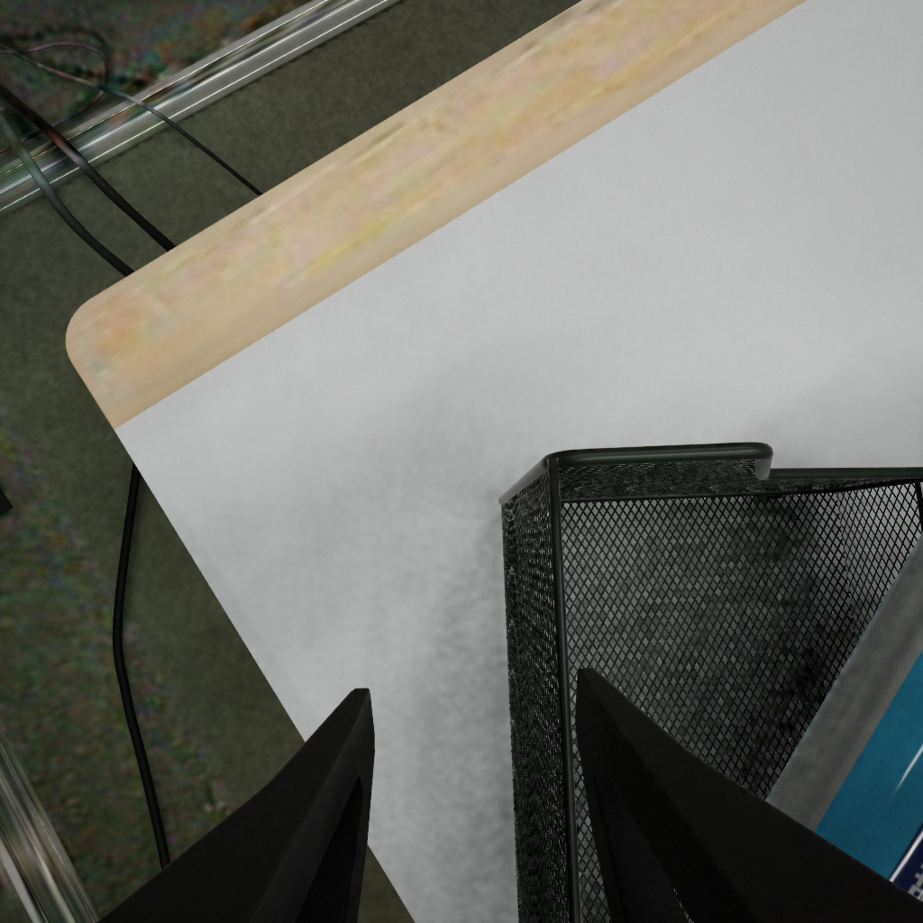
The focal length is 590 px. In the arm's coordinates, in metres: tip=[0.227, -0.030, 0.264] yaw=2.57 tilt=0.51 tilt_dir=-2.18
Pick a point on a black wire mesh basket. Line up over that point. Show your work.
Black wire mesh basket: pixel (751, 475)
Where the gripper would land: (459, 607)
Gap right in the image ≈ 0.098 m
Gap up in the image ≈ 0.050 m
Image right, in the arm's axes = (cos(yaw), sin(yaw)) = (cos(2.57), sin(2.57)) = (-0.841, 0.541)
Image up, in the arm's axes = (-sin(yaw), cos(yaw)) = (-0.541, -0.841)
Move = gap right × image right + gap up × image up = 0.098 × (-0.841, 0.541) + 0.050 × (-0.541, -0.841) = (-0.109, 0.011) m
New position = tip + move = (0.227, -0.030) + (-0.109, 0.011) = (0.118, -0.019) m
Distance to move = √((-0.109)² + 0.011²) = 0.110 m
Lined up already (within 0.02 m)? 0.110 ≥ 0.02, so no
